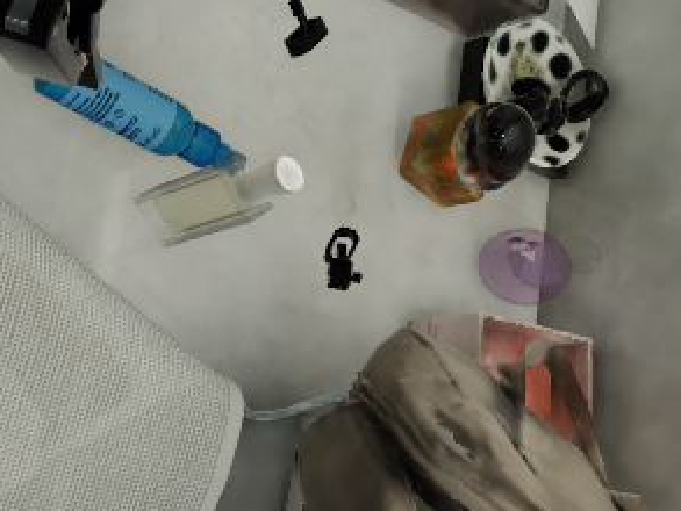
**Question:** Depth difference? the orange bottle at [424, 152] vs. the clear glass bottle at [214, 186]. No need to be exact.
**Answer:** 17cm

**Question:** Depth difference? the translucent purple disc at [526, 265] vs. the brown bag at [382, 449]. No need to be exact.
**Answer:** 20cm

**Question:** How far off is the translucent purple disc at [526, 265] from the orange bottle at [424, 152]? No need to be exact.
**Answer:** 10cm

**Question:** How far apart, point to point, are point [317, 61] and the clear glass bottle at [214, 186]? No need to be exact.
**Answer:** 18cm

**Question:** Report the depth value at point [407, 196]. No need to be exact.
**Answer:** 88cm

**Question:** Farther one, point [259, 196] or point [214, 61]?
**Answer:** point [214, 61]

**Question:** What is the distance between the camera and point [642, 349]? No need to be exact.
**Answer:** 86cm

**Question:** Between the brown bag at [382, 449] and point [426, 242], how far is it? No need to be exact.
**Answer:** 22cm

